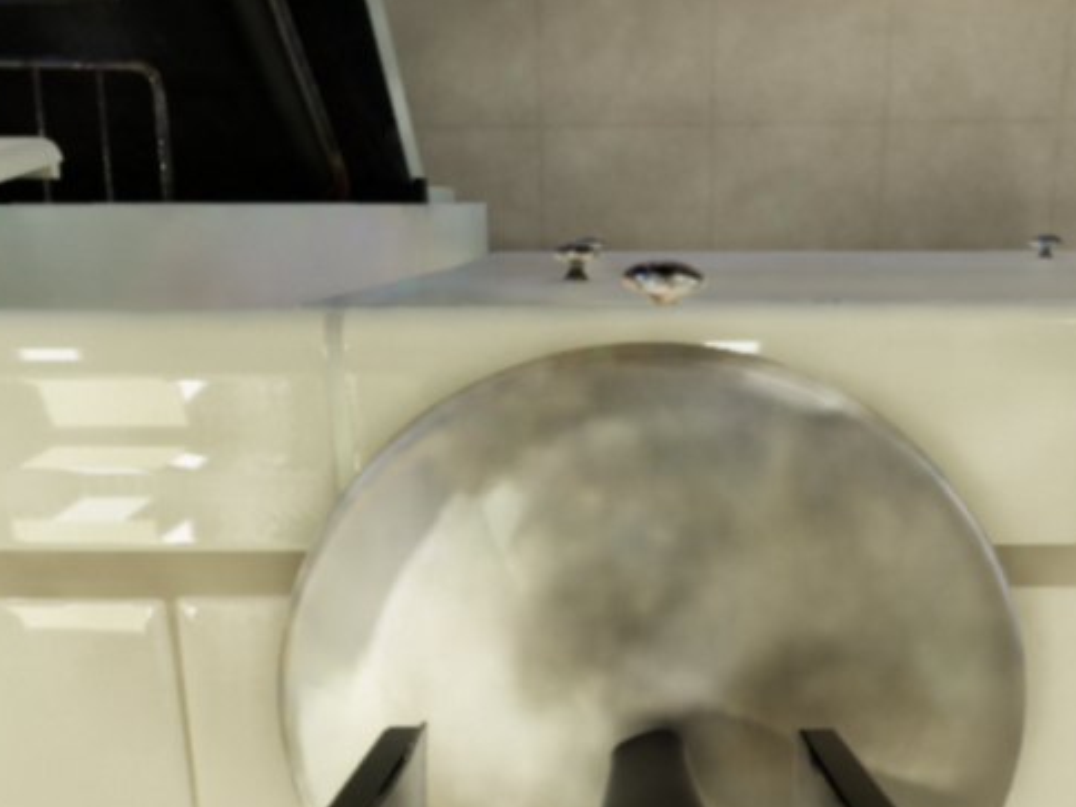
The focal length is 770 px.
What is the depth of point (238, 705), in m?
0.172
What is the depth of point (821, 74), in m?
1.010
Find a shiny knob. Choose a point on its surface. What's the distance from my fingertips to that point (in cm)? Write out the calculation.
Where the fingertips would meet: pixel (609, 770), depth ≈ 13.7 cm
Shiny knob: pixel (641, 279), depth ≈ 27.4 cm
Forward = object depth - fingertip depth = 27.4 - 13.7 = 13.7 cm
Right of the fingertips ≈ 1.1 cm
Down from the fingertips ≈ -10.3 cm
Distance = √(forward² + right² + down²) = √(13.7² + 1.1² + (-10.3)²) = 17.2 cm
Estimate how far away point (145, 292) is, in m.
0.285
